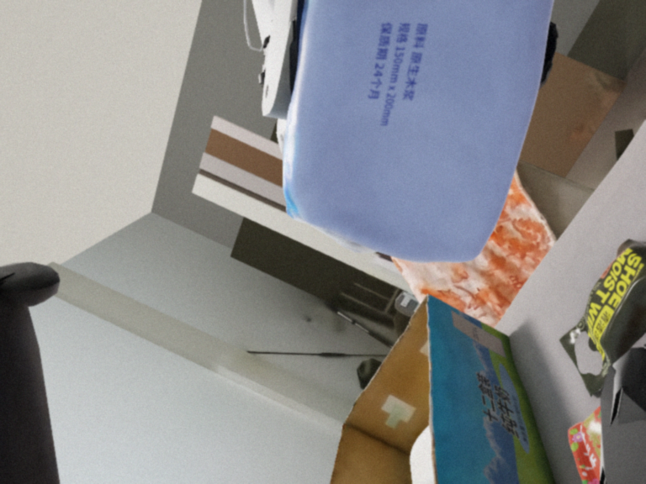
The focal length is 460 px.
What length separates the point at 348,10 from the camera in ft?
0.425

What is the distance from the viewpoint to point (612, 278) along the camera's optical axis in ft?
1.261

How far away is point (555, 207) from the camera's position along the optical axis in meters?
1.117

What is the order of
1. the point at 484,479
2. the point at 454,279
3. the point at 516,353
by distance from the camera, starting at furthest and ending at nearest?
1. the point at 454,279
2. the point at 516,353
3. the point at 484,479

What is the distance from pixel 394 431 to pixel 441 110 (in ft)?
2.023

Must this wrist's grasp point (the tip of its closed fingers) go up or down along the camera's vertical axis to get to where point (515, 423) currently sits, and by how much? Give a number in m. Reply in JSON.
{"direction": "down", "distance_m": 0.140}

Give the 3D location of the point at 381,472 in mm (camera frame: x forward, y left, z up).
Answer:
(625, -80, -316)

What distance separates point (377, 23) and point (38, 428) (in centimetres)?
12.6

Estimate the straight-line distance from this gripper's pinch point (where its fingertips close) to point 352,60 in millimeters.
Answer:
87

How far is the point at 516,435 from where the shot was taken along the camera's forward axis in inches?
15.87

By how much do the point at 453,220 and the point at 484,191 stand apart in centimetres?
1.4

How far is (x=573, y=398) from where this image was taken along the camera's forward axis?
39.8 cm

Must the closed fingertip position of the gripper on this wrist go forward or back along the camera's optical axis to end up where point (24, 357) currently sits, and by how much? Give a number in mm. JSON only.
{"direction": "back", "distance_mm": 32}

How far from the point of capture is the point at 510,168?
5.91 inches

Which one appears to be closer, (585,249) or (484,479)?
(484,479)

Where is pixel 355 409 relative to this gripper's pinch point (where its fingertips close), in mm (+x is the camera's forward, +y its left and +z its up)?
(562, -45, -218)

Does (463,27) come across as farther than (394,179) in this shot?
No

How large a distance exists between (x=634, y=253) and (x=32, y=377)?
415 millimetres

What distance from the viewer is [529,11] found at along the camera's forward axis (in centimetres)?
13.4

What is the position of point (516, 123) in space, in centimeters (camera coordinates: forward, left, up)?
(14.4, -6.1, 3.8)

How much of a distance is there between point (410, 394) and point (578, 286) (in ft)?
0.911

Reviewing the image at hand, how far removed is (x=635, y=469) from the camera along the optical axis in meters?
0.070

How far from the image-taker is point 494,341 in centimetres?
54.9

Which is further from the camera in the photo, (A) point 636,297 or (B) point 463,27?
(A) point 636,297

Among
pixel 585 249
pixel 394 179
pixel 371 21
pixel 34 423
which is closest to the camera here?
pixel 34 423

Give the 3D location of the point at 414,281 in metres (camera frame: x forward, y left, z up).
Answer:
(1.234, -0.247, -0.108)

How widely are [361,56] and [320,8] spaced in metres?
0.018
